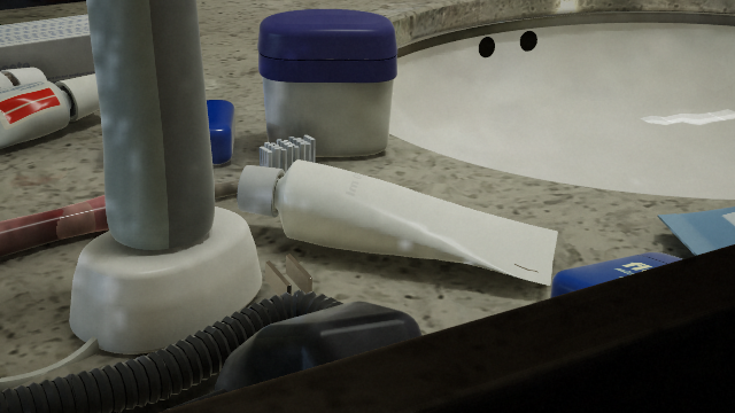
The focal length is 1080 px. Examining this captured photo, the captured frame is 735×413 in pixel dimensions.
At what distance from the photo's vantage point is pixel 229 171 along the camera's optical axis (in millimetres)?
438

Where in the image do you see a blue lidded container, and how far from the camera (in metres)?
[308,77], 0.431 metres

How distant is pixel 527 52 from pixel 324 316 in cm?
53.1

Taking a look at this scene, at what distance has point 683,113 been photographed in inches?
30.45

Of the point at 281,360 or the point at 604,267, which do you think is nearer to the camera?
the point at 281,360

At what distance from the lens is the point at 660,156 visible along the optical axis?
2.476 feet

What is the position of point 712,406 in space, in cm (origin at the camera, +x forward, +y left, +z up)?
(18.9, -6.0, -3.5)

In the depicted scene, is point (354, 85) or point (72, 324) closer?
point (72, 324)

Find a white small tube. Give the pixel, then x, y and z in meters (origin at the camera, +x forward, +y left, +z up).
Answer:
(377, 212), at (0.356, -0.003, -0.002)

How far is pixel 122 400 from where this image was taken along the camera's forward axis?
0.280m

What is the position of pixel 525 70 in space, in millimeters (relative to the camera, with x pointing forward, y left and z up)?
(762, -112, 96)

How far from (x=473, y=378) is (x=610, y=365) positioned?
2.4 centimetres

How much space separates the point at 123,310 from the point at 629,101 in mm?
547

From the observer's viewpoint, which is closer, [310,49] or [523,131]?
[310,49]

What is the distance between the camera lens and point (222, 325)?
0.298 meters

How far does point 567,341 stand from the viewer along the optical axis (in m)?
0.170

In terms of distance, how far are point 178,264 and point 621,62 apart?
53.9cm

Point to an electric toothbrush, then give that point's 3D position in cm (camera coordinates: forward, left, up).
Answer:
(178, 171), at (31.0, 5.4, 1.0)

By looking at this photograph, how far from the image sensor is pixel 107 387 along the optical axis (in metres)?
0.278

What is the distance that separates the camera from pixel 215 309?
324 millimetres
